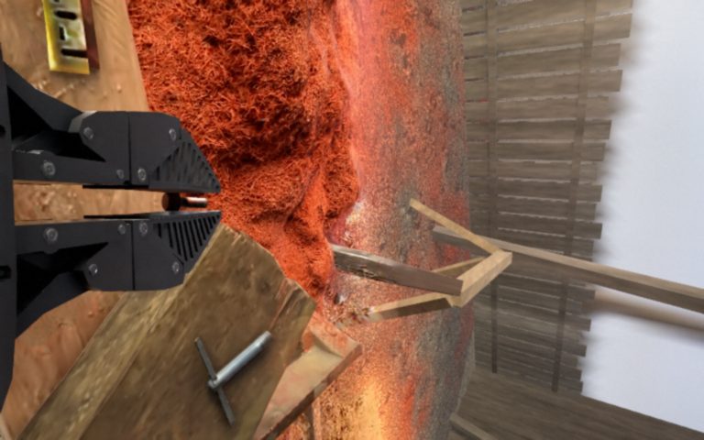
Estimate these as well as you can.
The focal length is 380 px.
[INFO] the slotted metal plate @ <60, 16> → the spot at pixel <201, 277> length: 22.3 cm
[INFO] farther from camera (the slotted metal plate @ <60, 16> vs the spot at pixel <59, 171>): the slotted metal plate @ <60, 16>
[INFO] the spot at pixel <259, 266> / the spot at pixel <59, 171> distance: 29.4 cm
[INFO] the spot at pixel <366, 156> camera distance: 179.4 cm
[INFO] depth order the spot at pixel <259, 266> vs the spot at pixel <201, 277> - farther: the spot at pixel <259, 266>
[INFO] depth of the spot at pixel <238, 313>: 36.9 cm
[INFO] the spot at pixel <288, 418> vs the spot at pixel <212, 114> nearer: the spot at pixel <288, 418>
